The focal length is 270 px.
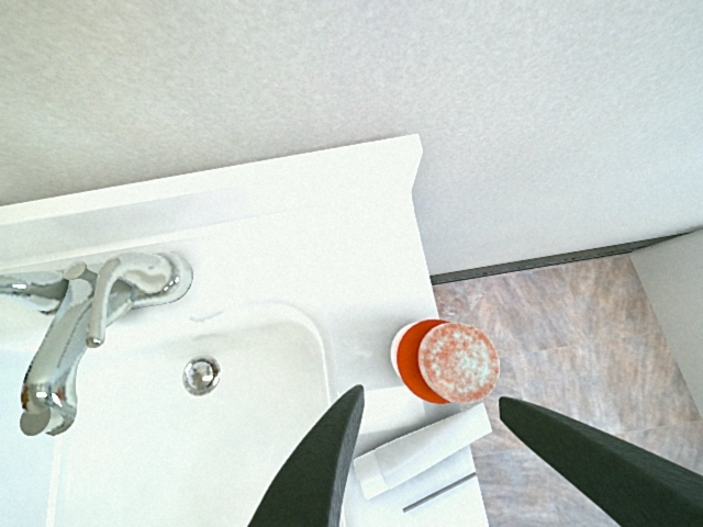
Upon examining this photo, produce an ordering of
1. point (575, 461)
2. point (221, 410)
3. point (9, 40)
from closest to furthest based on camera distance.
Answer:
point (575, 461)
point (9, 40)
point (221, 410)

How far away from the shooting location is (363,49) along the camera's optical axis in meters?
0.17

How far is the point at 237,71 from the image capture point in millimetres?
165

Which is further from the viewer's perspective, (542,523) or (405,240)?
(542,523)

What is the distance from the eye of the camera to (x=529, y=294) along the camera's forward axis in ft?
3.56

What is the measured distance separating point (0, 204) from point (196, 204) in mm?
178

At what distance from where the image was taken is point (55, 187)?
23.7 centimetres

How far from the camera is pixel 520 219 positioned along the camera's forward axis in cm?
52.1

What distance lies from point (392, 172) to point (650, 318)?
1.39 metres

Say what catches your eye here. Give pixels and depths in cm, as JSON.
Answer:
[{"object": "sink drain stopper", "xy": [203, 369], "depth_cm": 38.6}, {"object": "round coral-pink container", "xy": [470, 359], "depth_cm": 17.5}, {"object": "white tube", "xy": [433, 441], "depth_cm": 21.2}]

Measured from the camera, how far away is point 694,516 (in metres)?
0.07

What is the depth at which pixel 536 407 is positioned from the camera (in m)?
0.12

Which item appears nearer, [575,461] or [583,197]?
[575,461]

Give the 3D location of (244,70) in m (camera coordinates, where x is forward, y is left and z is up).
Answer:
(0.165, 0.065, 0.118)

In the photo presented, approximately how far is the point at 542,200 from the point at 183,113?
19.76 inches

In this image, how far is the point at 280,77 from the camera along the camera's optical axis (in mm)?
173

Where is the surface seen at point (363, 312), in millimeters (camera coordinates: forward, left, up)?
(264, -11, -48)

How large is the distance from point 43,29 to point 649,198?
2.705 ft
